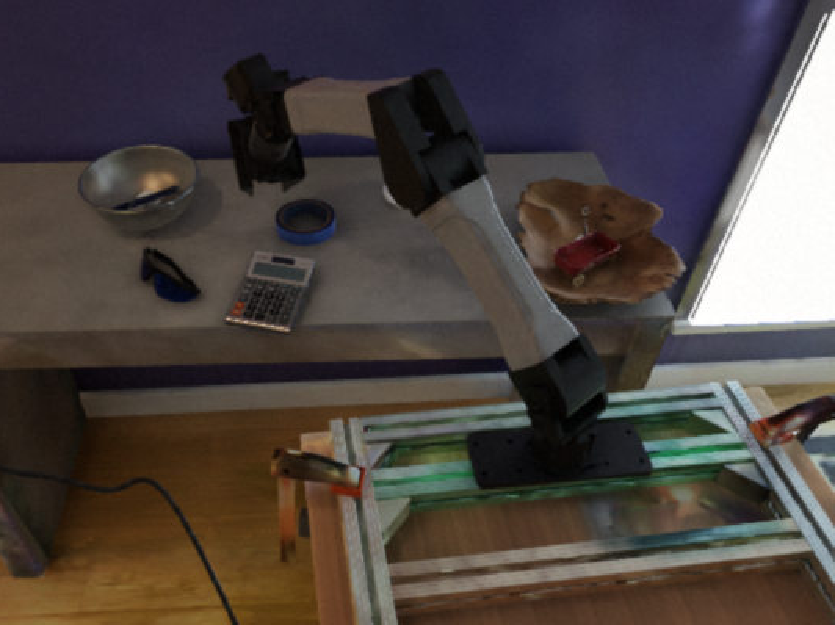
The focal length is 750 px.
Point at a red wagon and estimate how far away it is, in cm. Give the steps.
Location: (580, 262)
Edge pixels: (556, 269), (600, 231)
Apparent size = √((600 - 556)² + (269 - 231)²) = 58 px
Physical size ≈ 9.1 cm
Distance from the camera = focal length × physical size / apparent size = 750 × 9.1 / 58 = 117.7 cm
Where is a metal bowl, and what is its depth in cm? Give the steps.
Location: (126, 163)
Edge pixels: (78, 187), (194, 187)
Apparent size = 194 - 78 = 116 px
Physical size ≈ 19.1 cm
Distance from the camera = focal length × physical size / apparent size = 750 × 19.1 / 116 = 123.5 cm
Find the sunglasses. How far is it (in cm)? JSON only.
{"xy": [185, 289], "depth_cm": 111.8}
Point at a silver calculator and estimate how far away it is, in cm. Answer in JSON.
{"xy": [268, 301], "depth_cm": 110.7}
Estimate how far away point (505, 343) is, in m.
0.793
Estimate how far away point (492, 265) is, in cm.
76.4
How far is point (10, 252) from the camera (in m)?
1.221
